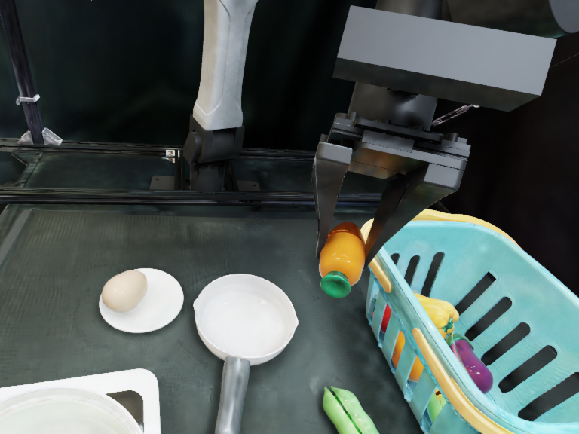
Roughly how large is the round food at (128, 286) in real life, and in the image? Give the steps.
True size ≈ 5.6 cm
Opposite edges: (107, 308), (143, 273)
Size in pixels = sqrt((143 - 107)^2 + (308 - 273)^2) = 50 px
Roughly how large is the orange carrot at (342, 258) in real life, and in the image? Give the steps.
True size ≈ 5.4 cm
Opposite edges: (331, 296), (350, 233)
Size in pixels = sqrt((350 - 331)^2 + (296 - 233)^2) = 66 px
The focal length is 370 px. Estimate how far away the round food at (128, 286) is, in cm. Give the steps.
Distance from the camera = focal length * true size / size in pixels = 370 * 5.6 / 50 = 41.4 cm
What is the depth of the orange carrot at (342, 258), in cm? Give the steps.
Distance from the camera = focal length * true size / size in pixels = 370 * 5.4 / 66 = 30.3 cm
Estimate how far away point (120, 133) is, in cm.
74.2
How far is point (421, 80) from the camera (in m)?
0.176
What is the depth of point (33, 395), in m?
0.208
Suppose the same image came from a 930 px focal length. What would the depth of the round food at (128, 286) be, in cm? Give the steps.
Distance from the camera = focal length * true size / size in pixels = 930 * 5.6 / 50 = 104.2 cm
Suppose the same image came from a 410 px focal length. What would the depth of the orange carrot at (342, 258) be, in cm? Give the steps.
Distance from the camera = focal length * true size / size in pixels = 410 * 5.4 / 66 = 33.5 cm
